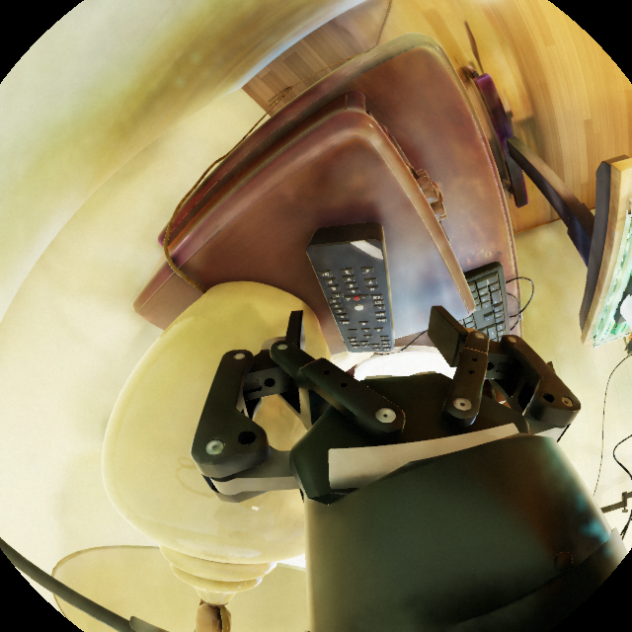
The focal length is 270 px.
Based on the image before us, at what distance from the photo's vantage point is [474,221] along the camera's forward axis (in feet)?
0.949

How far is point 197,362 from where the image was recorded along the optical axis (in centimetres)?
16.2

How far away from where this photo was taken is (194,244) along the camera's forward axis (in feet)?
0.717

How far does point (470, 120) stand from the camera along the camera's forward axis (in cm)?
18.8

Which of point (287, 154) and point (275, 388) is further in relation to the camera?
point (287, 154)

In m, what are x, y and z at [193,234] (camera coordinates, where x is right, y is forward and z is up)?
(-0.109, 0.215, 0.072)

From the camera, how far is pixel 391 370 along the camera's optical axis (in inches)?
24.65

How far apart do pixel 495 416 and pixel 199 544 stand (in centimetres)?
16.2

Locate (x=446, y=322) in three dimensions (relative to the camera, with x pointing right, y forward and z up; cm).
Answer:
(7.2, 13.7, -0.4)

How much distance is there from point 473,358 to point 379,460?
2.34 inches

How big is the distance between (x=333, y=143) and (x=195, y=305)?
17.5 centimetres

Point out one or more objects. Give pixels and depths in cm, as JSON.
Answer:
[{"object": "black remote control", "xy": [342, 249], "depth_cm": 17.5}, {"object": "brown cable", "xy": [183, 276], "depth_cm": 24.1}]

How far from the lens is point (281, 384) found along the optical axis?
116mm

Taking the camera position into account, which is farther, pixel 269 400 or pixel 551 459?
pixel 269 400

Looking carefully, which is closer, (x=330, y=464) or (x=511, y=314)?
(x=330, y=464)

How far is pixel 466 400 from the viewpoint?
74mm

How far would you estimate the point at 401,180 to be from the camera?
152 mm

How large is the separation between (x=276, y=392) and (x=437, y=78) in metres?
0.286
